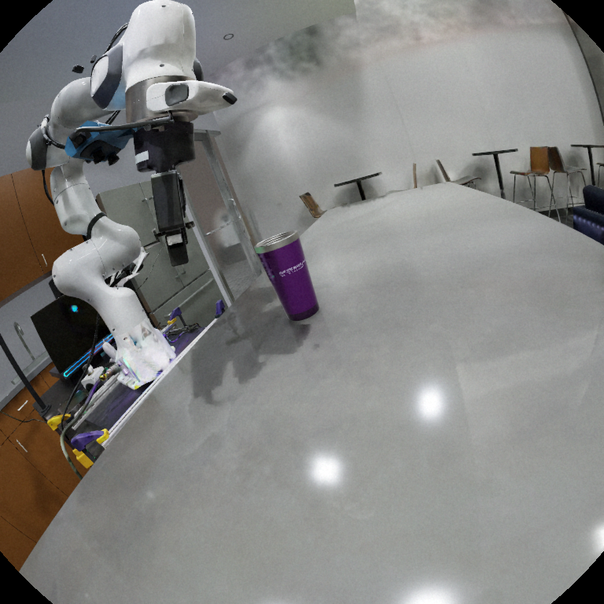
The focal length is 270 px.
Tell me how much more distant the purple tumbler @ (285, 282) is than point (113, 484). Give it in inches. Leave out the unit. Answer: 9
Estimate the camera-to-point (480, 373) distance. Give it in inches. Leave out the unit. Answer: 10
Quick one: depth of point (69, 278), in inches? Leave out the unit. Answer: 18
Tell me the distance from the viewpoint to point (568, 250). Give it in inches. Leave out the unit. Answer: 14
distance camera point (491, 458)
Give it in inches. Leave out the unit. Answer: 6
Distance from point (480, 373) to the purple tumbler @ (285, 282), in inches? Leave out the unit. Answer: 13
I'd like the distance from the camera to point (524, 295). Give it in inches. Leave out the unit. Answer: 13
